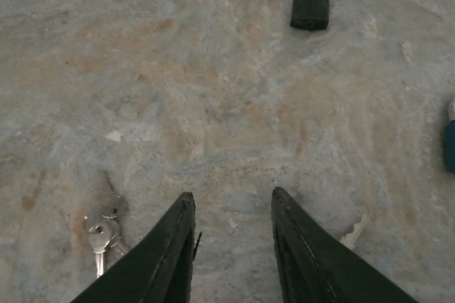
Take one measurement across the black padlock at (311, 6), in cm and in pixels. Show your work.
Actual size: about 3.2 cm
Edge pixels: (292, 5), (329, 8)
Size in pixels = sqrt((329 - 292)^2 + (8 - 5)^2) = 37 px
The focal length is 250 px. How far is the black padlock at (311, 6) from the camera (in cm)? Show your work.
Distance = focal length * actual size / size in pixels = 250 * 3.2 / 37 = 21.6 cm
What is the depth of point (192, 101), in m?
0.202
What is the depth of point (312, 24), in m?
0.217
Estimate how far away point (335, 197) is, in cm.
16.7
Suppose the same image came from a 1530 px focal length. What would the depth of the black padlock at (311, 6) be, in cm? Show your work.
Distance = focal length * actual size / size in pixels = 1530 * 3.2 / 37 = 132.3 cm
